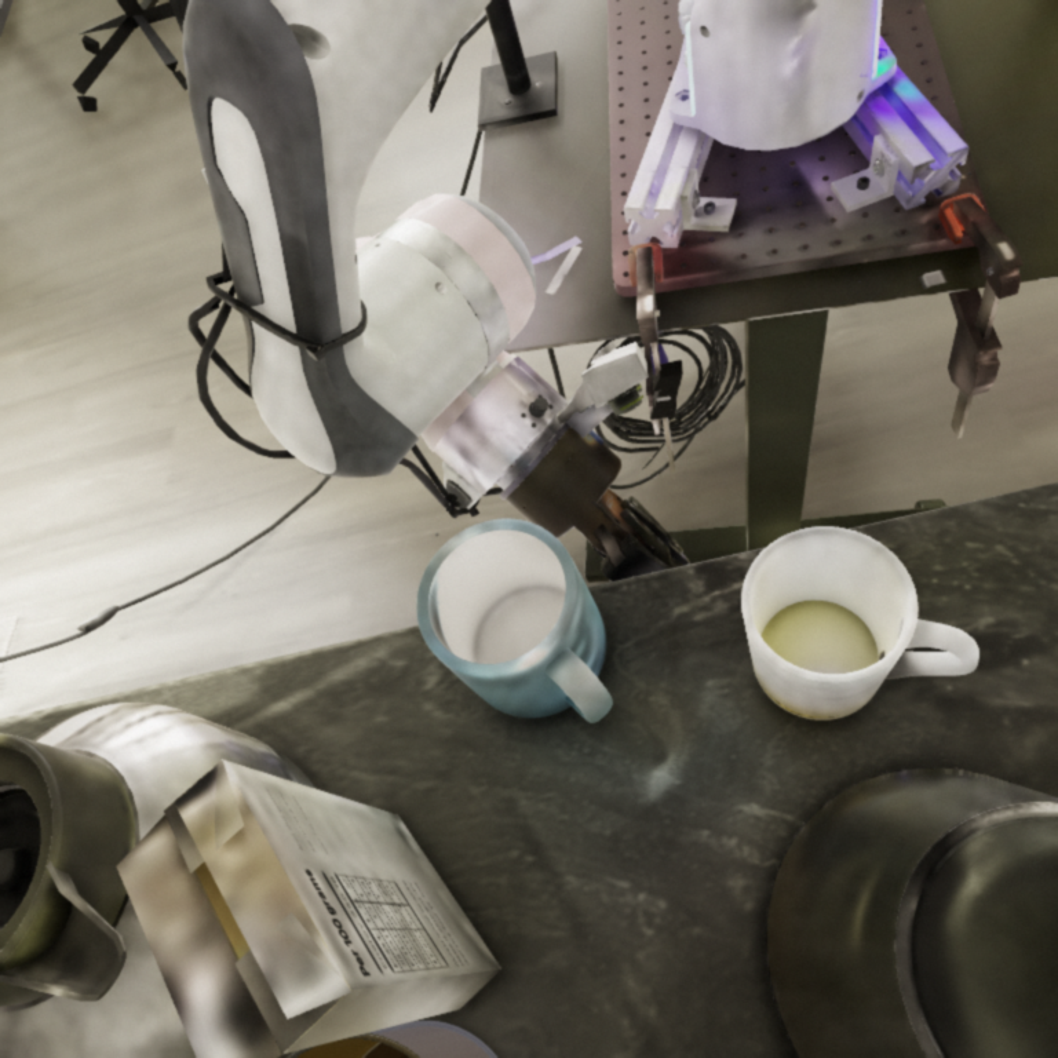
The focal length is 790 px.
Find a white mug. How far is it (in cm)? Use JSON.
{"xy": [830, 579], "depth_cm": 39.6}
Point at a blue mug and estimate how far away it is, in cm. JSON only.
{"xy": [485, 591], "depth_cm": 45.5}
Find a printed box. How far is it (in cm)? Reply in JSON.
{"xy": [241, 880], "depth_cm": 26.7}
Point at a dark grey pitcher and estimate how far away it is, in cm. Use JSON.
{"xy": [850, 982], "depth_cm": 25.5}
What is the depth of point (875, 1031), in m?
0.241
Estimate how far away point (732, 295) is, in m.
0.685
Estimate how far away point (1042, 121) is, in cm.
68.6
